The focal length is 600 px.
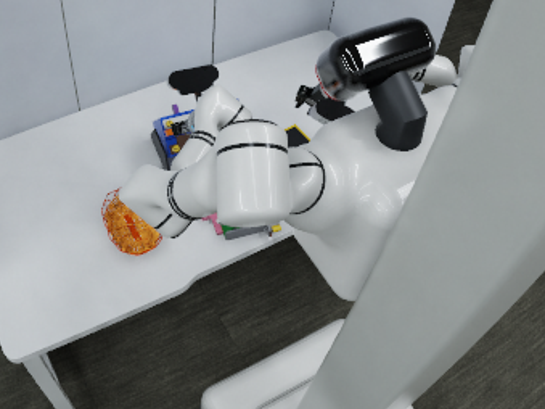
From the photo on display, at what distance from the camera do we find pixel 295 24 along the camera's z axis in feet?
5.681

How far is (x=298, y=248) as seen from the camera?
2.209 meters

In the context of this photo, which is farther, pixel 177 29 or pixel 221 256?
pixel 177 29

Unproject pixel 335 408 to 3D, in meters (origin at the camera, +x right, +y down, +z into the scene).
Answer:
(0.126, 0.400, 1.138)

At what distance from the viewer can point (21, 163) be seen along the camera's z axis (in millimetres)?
1382

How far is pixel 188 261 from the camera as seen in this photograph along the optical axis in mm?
1286

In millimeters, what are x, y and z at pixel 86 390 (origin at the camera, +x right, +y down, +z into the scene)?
(-587, 602, 1803)

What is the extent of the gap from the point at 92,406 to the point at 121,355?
0.657 feet

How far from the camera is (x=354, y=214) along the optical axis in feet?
2.514

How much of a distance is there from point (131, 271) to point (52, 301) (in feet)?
0.594

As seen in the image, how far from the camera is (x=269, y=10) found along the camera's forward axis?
162.6cm

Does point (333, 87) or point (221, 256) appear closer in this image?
point (333, 87)

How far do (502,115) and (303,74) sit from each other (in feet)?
3.964

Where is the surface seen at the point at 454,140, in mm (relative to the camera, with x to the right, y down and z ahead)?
(179, -60, 570)

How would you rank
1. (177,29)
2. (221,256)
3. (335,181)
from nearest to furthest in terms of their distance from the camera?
(335,181), (221,256), (177,29)

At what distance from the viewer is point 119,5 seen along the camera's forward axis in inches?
52.50

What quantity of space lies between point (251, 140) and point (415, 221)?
211mm

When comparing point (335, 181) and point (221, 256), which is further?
point (221, 256)

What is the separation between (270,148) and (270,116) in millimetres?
933

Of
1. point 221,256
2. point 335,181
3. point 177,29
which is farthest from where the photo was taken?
point 177,29

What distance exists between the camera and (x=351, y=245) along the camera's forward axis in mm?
817

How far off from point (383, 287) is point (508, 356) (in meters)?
1.488

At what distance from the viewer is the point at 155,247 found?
125.3cm
